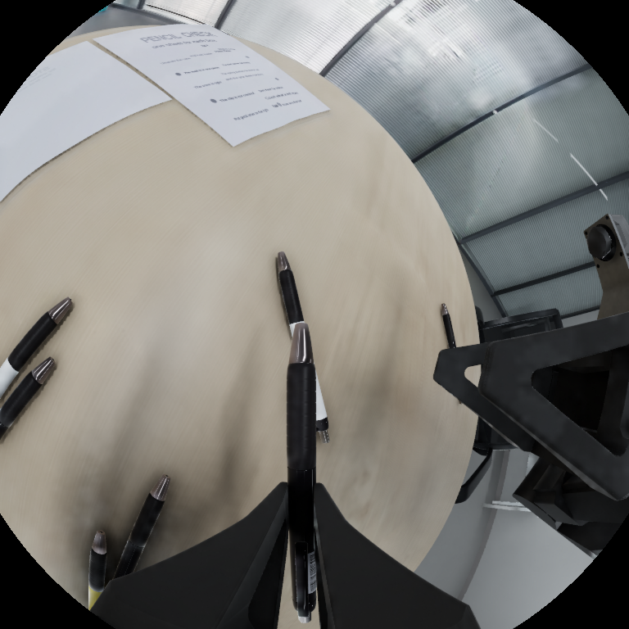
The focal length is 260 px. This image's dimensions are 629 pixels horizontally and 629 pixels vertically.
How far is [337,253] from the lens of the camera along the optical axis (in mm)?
226

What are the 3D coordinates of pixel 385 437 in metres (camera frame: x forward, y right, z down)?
(0.213, 0.066, 0.114)

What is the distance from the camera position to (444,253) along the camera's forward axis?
0.377 m

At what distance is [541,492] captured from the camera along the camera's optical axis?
17.4cm

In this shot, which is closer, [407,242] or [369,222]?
[369,222]

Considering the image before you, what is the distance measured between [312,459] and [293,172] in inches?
9.21

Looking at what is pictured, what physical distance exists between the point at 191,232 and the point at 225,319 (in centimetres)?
6.4

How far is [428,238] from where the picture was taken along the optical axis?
1.156 ft

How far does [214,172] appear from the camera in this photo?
171 millimetres

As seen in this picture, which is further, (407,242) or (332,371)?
(407,242)

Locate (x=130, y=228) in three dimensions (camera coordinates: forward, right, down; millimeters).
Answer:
(128, -117, -55)

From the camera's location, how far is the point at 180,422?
0.410 ft

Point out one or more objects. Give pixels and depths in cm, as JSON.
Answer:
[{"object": "black writing utensil", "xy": [302, 537], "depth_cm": 6.9}, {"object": "white writing utensil", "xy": [33, 334], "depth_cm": 7.5}, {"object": "white paper sheet", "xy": [220, 100], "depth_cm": 18.6}]

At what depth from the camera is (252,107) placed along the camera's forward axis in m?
0.208

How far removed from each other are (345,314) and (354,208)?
12.3cm

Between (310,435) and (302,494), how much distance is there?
0.074 ft

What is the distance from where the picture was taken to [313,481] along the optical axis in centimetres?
7.8

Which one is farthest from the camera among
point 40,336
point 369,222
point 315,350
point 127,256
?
point 369,222
